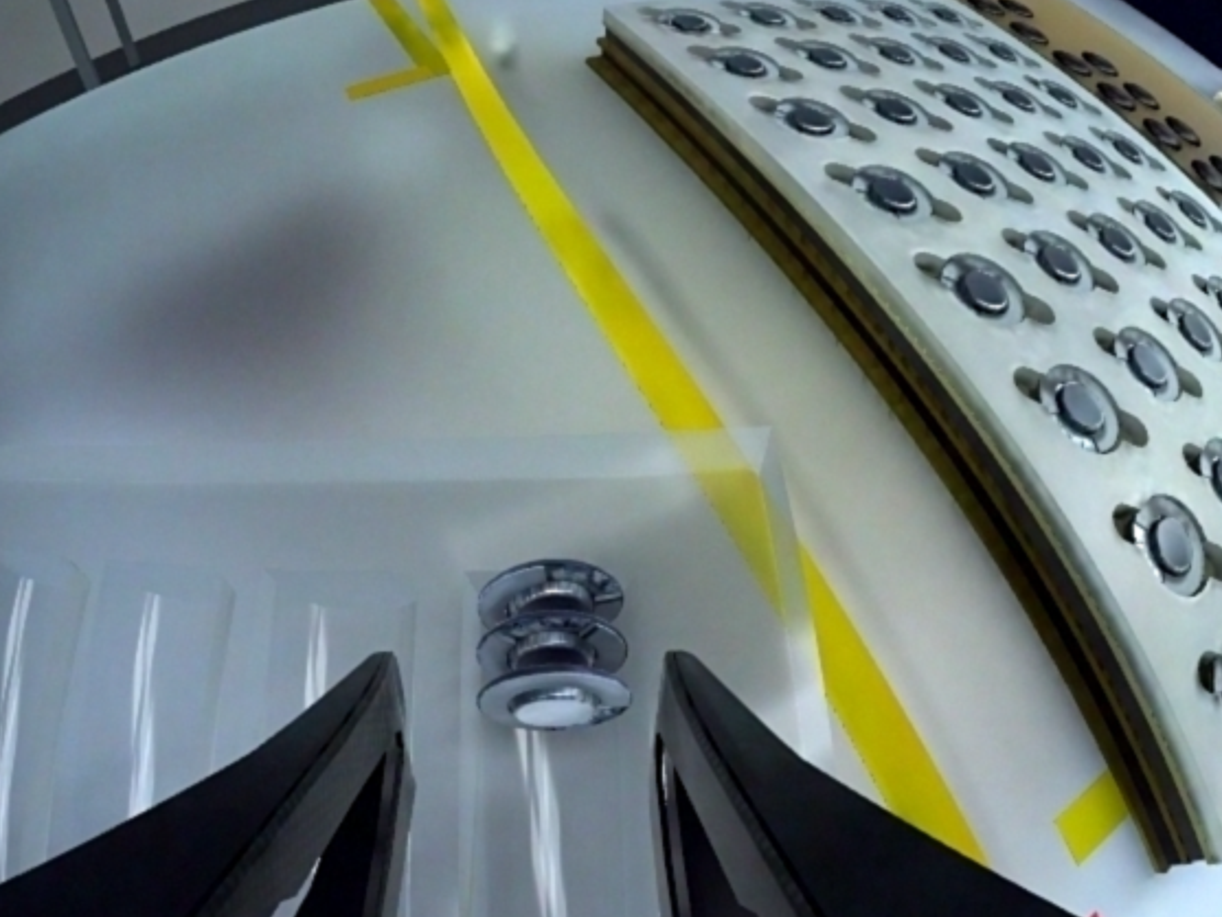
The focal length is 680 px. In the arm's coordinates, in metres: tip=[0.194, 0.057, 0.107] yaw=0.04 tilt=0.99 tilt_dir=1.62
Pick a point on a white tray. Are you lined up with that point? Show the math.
White tray: at (1146, 648)
Spot straight below the gripper: (537, 738)
Gap right in the image ≈ 0.151 m
Gap up in the image ≈ -0.006 m (as if seen from straight overhead; perspective puts the point's pixel above the landing spot)
Image right, in the arm's axes = (cos(yaw), sin(yaw)) = (cos(0.04), sin(0.04)) = (0.999, 0.040)
Image up, in the arm's axes = (-sin(yaw), cos(yaw)) = (-0.040, 0.999)
Move = gap right · image right + gap up · image up = 0.151 · (0.999, 0.040) + (-0.006) · (-0.040, 0.999) = (0.151, 0.000) m
Target = tip + move = (0.194, 0.057) + (0.151, 0.000) = (0.345, 0.057) m
Distance to move = √(0.151² + 0.000²) = 0.151 m
Lined up (within 0.02 m)? 0.151 ≥ 0.02, so no
